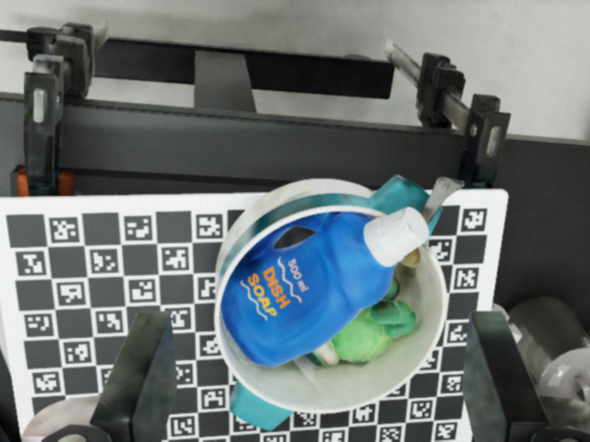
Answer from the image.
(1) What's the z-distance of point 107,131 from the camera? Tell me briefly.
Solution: Maybe 430 millimeters.
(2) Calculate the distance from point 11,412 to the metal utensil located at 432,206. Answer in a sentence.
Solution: I'd say 351 millimeters.
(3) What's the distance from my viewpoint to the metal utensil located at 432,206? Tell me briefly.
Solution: Close to 340 millimeters.
